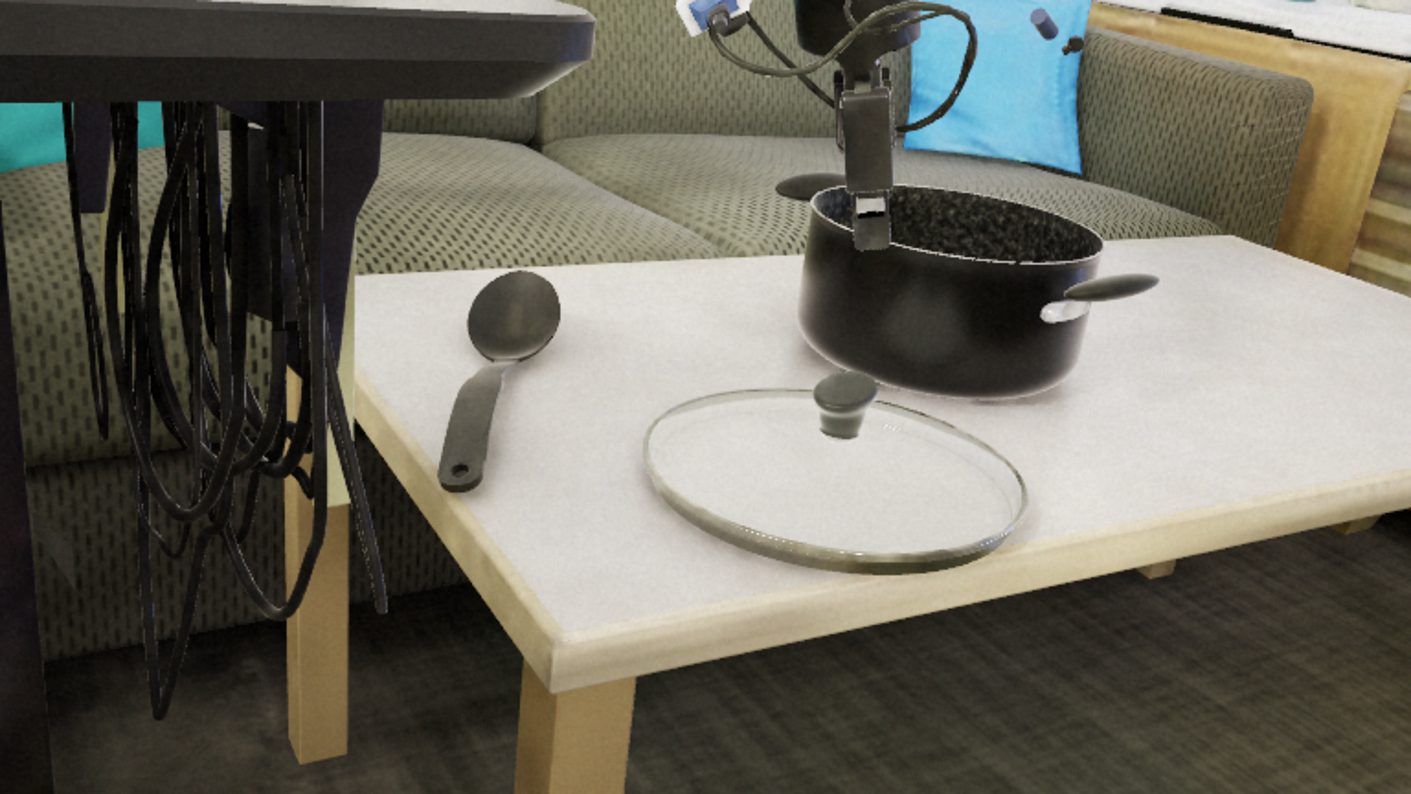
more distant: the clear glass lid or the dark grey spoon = The dark grey spoon
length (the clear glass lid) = 23 cm
